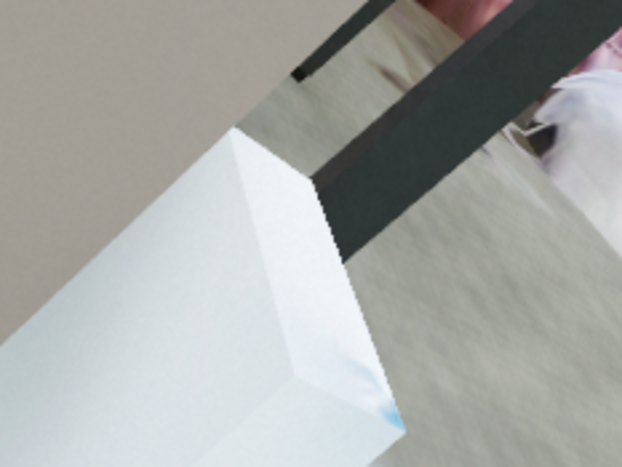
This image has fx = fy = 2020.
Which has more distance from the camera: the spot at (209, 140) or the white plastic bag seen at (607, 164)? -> white plastic bag seen at (607, 164)
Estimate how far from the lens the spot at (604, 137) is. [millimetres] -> 2074
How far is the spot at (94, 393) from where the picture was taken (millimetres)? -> 847
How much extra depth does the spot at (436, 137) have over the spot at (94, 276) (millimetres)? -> 237
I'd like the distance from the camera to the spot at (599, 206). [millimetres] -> 2042
